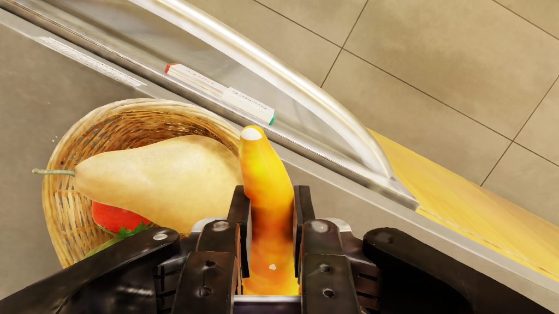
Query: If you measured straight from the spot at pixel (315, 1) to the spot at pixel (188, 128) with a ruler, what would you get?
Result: That's roughly 90.2 centimeters.
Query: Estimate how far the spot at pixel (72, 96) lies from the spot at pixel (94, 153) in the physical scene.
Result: The distance is about 5.8 centimeters.
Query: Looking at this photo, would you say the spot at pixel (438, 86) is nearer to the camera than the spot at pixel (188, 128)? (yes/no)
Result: No
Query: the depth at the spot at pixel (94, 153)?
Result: Somewhere near 25.4 centimeters.
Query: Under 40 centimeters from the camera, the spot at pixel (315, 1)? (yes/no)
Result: No
